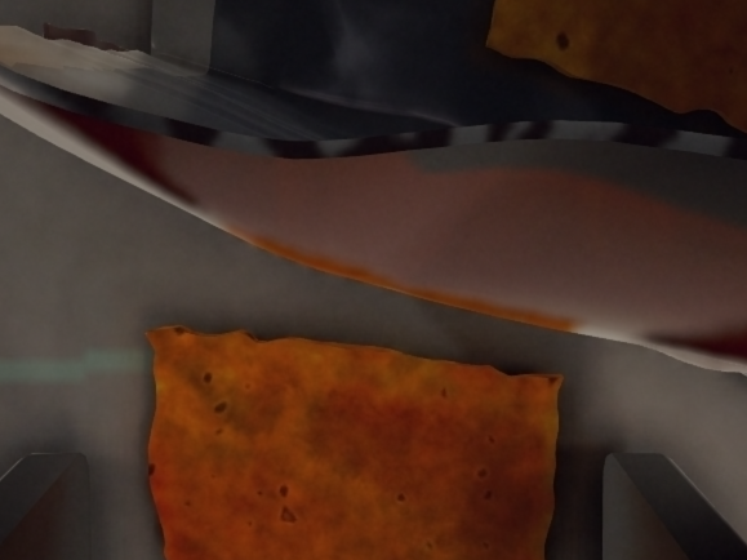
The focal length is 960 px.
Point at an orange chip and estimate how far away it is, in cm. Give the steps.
Position in the image: (279, 443)
Endpoints: (148, 475), (554, 500)
Apparent span = √((554 − 148)² + (500 − 475)²) = 407 px
True span ≈ 4.2 cm
Depth = focal length × true span / apparent span = 960 × 4.2 / 407 = 9.9 cm
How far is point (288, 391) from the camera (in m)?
0.099
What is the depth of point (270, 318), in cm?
10.1
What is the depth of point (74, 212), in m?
0.100
